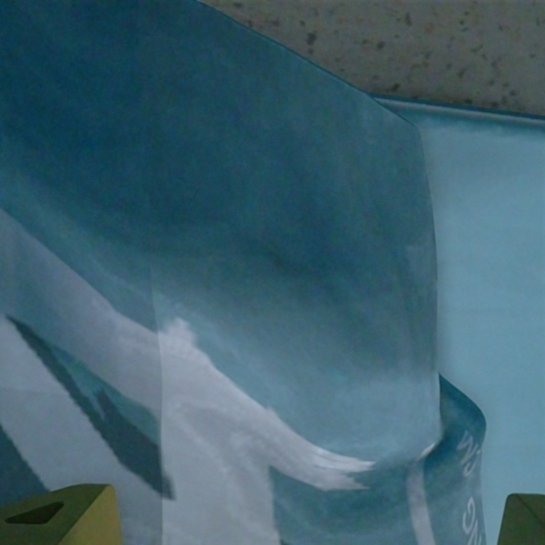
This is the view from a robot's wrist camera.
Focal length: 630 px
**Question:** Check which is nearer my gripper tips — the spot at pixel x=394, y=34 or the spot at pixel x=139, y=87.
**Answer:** the spot at pixel x=139, y=87

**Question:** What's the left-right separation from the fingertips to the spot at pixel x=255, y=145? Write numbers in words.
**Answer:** left: ten millimetres

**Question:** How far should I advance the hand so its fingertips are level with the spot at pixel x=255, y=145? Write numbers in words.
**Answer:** twenty-eight millimetres

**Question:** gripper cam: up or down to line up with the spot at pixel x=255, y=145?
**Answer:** up

